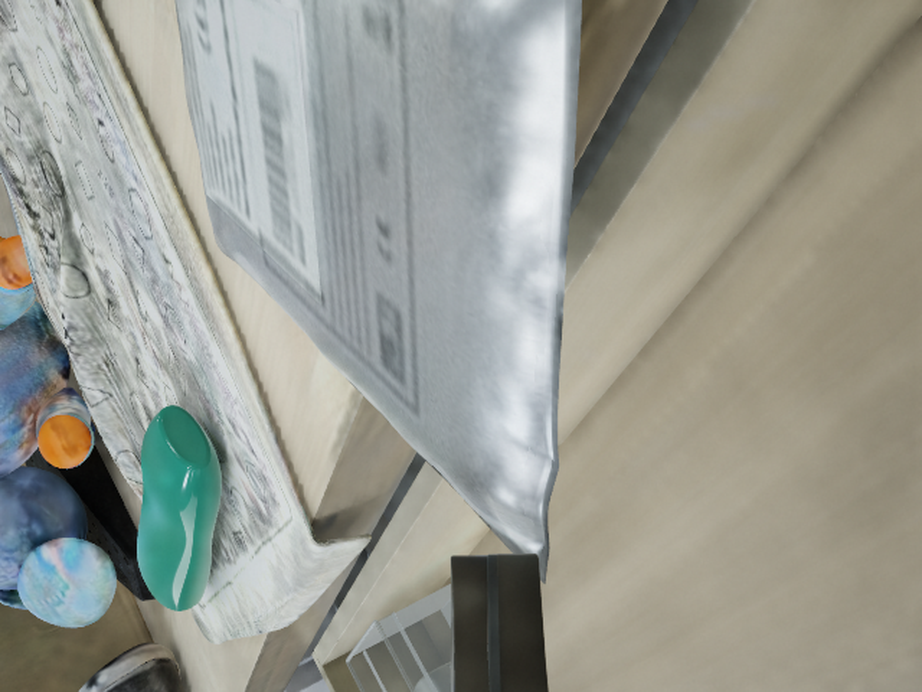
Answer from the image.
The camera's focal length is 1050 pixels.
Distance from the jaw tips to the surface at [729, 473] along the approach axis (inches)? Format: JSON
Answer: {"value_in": 8.5}
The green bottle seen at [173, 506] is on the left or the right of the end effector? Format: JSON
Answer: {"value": "left"}
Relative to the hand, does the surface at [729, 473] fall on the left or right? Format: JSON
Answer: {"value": "right"}
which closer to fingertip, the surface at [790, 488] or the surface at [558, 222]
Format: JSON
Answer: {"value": "surface at [558, 222]"}
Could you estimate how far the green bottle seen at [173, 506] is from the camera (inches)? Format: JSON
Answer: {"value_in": 18.0}
